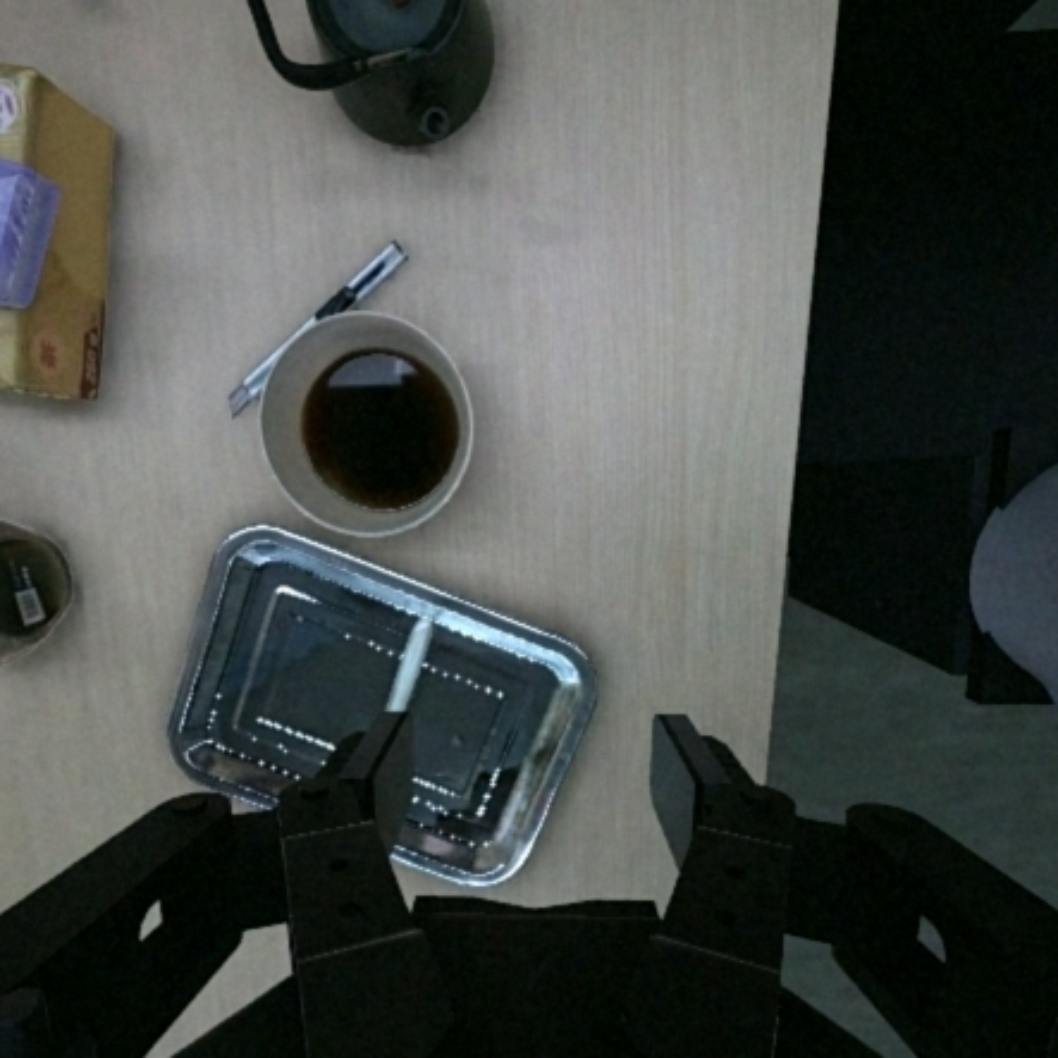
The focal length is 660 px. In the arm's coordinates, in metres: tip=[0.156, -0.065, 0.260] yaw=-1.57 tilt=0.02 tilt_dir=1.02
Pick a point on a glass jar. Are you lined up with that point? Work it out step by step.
Glass jar: pixel (29, 574)
Where the gripper would land: (538, 575)
Gap right in the picture ≈ -0.320 m
Gap up in the picture ≈ 0.004 m
Picture right, in the arm's axes = (cos(yaw), sin(yaw)) = (cos(-1.57), sin(-1.57)) = (0.001, -1.000)
Picture up, in the arm's axes = (-sin(yaw), cos(yaw)) = (1.000, 0.001)
Move = gap right × picture right + gap up × picture up = -0.320 × (0.001, -1.000) + 0.004 × (1.000, 0.001) = (0.004, 0.320) m
Goal = tip + move = (0.156, -0.065) + (0.004, 0.320) = (0.160, 0.255) m
Length of the move = √(0.004² + 0.320²) = 0.320 m
Lined up (within 0.02 m)? 0.320 ≥ 0.02, so no
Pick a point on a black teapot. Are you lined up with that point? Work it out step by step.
Black teapot: pixel (426, 87)
Where the gripper would land: (538, 575)
Gap right in the picture ≈ -0.059 m
Gap up in the picture ≈ 0.261 m
Picture right, in the arm's axes = (cos(yaw), sin(yaw)) = (cos(-1.57), sin(-1.57)) = (0.001, -1.000)
Picture up, in the arm's axes = (-sin(yaw), cos(yaw)) = (1.000, 0.001)
Move = gap right × picture right + gap up × picture up = -0.059 × (0.001, -1.000) + 0.261 × (1.000, 0.001) = (0.261, 0.059) m
Goal = tip + move = (0.156, -0.065) + (0.261, 0.059) = (0.417, -0.006) m
Length of the move = √(0.261² + 0.059²) = 0.268 m
Lined up (within 0.02 m)? 0.268 ≥ 0.02, so no
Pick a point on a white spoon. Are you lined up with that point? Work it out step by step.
White spoon: pixel (421, 629)
Where the gripper would land: (538, 575)
Gap right in the picture ≈ -0.077 m
Gap up in the picture ≈ -0.035 m
Picture right, in the arm's axes = (cos(yaw), sin(yaw)) = (cos(-1.57), sin(-1.57)) = (0.001, -1.000)
Picture up, in the arm's axes = (-sin(yaw), cos(yaw)) = (1.000, 0.001)
Move = gap right × picture right + gap up × picture up = -0.077 × (0.001, -1.000) + (-0.035) × (1.000, 0.001) = (-0.035, 0.077) m
Goal = tip + move = (0.156, -0.065) + (-0.035, 0.077) = (0.121, 0.012) m
Length of the move = √((-0.035)² + 0.077²) = 0.085 m
Lined up (within 0.02 m)? 0.085 ≥ 0.02, so no
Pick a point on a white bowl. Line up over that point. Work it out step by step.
White bowl: pixel (347, 464)
Where the gripper would land: (538, 575)
Gap right in the picture ≈ -0.116 m
Gap up in the picture ≈ 0.071 m
Picture right, in the arm's axes = (cos(yaw), sin(yaw)) = (cos(-1.57), sin(-1.57)) = (0.001, -1.000)
Picture up, in the arm's axes = (-sin(yaw), cos(yaw)) = (1.000, 0.001)
Move = gap right × picture right + gap up × picture up = -0.116 × (0.001, -1.000) + 0.071 × (1.000, 0.001) = (0.071, 0.116) m
Goal = tip + move = (0.156, -0.065) + (0.071, 0.116) = (0.227, 0.051) m
Length of the move = √(0.071² + 0.116²) = 0.136 m
Lined up before moving (within 0.02 m)? 0.136 ≥ 0.02, so no
